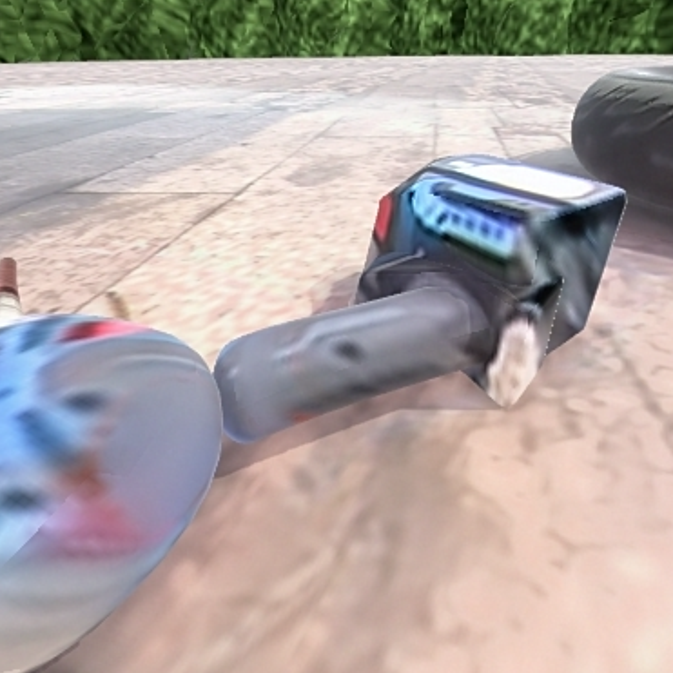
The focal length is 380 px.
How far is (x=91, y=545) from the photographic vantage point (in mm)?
93

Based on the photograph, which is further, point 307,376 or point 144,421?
point 307,376

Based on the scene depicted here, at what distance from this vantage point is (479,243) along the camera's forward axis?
141 millimetres

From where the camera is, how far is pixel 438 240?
167mm

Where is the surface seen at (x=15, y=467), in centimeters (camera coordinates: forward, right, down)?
(9.5, -5.9, 2.6)

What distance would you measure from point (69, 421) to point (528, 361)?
137 mm

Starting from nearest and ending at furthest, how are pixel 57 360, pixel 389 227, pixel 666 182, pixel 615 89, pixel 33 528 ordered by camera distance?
pixel 33 528 → pixel 57 360 → pixel 389 227 → pixel 666 182 → pixel 615 89

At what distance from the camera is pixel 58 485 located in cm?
9.3

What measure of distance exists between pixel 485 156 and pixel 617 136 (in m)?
0.202

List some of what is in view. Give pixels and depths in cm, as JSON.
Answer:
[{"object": "blue cordless impact driver", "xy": [97, 438], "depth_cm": 9.9}]

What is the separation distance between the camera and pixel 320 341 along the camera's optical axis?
131 mm

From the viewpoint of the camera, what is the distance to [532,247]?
0.121 meters

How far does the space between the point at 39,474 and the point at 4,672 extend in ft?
0.128

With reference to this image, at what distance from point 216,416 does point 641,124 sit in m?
0.373

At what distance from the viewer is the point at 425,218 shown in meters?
0.173

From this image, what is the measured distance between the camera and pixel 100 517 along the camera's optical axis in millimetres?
93

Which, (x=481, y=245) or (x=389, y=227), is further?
(x=389, y=227)

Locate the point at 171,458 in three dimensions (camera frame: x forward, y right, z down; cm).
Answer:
(10.3, -3.5, 2.8)
